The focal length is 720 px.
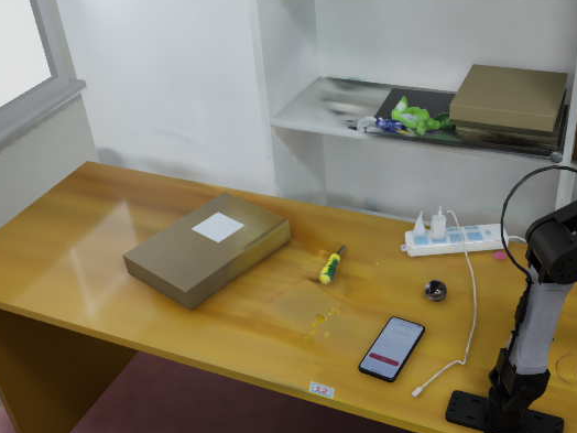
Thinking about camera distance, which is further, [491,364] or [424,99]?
[424,99]

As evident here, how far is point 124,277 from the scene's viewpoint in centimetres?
172.6

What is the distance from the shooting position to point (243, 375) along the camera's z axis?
1.439 metres

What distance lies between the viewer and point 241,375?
1442mm

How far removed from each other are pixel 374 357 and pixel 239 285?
38.8cm

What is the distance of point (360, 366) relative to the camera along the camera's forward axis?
1410mm

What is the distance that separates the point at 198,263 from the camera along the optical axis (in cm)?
164.3

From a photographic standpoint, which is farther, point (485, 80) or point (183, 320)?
point (485, 80)

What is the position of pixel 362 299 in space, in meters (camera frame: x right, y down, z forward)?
(0.164, 0.182, 1.587)

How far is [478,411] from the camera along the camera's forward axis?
1.296 metres

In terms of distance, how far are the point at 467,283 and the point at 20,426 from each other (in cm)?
135.1

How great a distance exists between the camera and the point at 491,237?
1.681 m

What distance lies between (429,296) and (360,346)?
0.197 meters

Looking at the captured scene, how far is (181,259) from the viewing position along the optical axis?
166.2cm

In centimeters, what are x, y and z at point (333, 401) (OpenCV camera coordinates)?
(8.5, 35.0, 136.5)

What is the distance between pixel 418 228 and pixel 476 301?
23.7 centimetres

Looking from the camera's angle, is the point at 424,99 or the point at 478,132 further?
the point at 424,99
